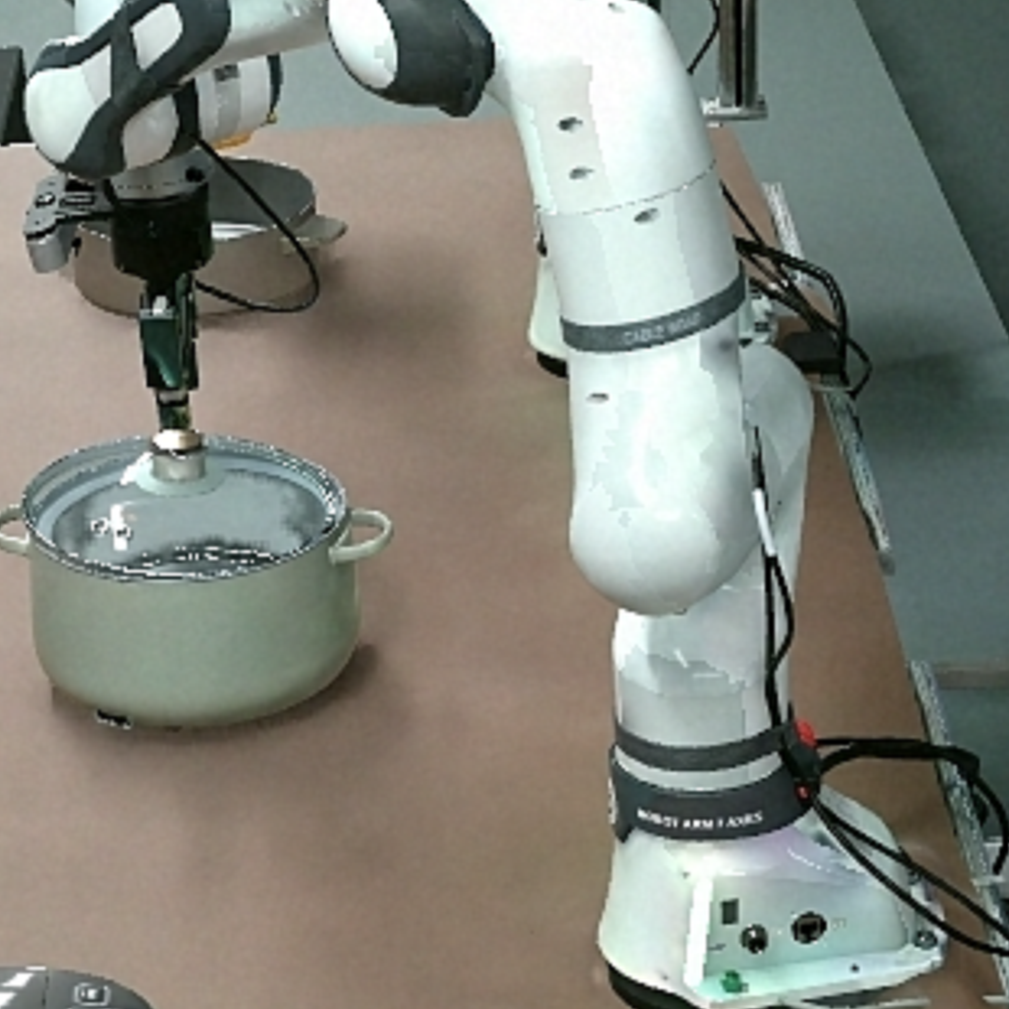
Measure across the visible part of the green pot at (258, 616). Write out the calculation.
Physical span ≈ 24.7 cm
Edge pixels: (33, 627), (357, 581)
Span in the image = √((357 − 33)² + (627 − 581)²) = 327 px
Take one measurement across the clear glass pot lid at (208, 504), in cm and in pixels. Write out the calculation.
Physical span ≈ 23.6 cm
Edge pixels: (23, 504), (335, 504)
Span in the image = 335 − 23 = 312 px
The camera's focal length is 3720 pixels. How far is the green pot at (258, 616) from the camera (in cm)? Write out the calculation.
Depth = focal length × physical span / span in the image = 3720 × 24.7 / 327 = 281.0 cm
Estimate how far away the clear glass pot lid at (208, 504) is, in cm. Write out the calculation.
Depth = focal length × physical span / span in the image = 3720 × 23.6 / 312 = 281.4 cm
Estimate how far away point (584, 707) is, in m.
2.787
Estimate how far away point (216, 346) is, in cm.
347.9
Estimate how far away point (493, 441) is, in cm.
324.1
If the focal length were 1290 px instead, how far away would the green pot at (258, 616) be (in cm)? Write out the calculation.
Depth = focal length × physical span / span in the image = 1290 × 24.7 / 327 = 97.4 cm
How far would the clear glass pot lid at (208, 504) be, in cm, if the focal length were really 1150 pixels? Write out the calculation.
Depth = focal length × physical span / span in the image = 1150 × 23.6 / 312 = 87.0 cm
